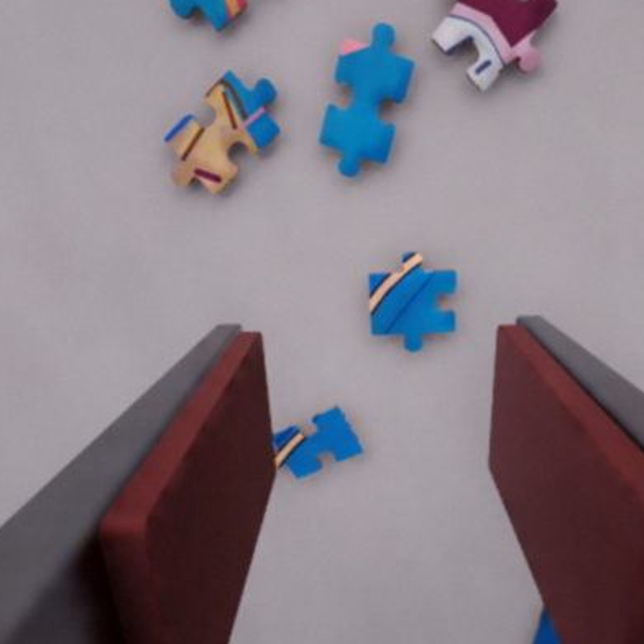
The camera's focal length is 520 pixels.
| the point at (516, 186) lateral displacement relative to the gripper | 1.2 inches right. |
| end effector approach distance the point at (344, 396) | 2.1 inches. |
| forward gap from the gripper tips along the approach axis to the point at (516, 186) | 2.0 inches. |
| Aim at the point at (516, 186) image vertical direction | Up. |
| the point at (344, 396) lateral offset relative to the gripper | 0.3 inches left. |
